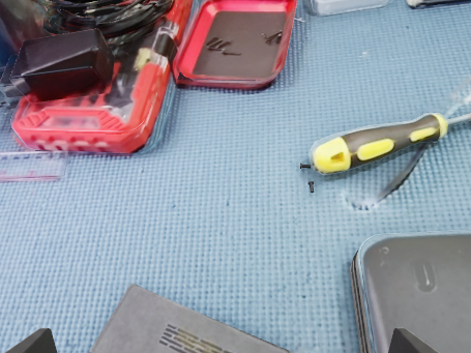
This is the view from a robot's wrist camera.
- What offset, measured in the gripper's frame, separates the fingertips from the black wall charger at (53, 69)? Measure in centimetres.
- left by 12.1 cm / up by 3.7 cm / forward by 21.2 cm
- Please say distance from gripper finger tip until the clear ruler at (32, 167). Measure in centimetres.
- roughly 25.4 cm
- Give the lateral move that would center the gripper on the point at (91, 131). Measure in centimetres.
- left by 9.6 cm
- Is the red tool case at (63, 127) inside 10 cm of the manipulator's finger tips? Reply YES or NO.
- NO
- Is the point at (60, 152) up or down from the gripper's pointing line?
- down
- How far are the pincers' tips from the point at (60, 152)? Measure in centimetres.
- roughly 24.8 cm
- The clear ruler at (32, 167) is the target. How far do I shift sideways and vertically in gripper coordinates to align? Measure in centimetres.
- left by 14.8 cm / down by 3.3 cm
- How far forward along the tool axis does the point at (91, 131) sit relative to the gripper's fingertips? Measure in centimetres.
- roughly 19.6 cm
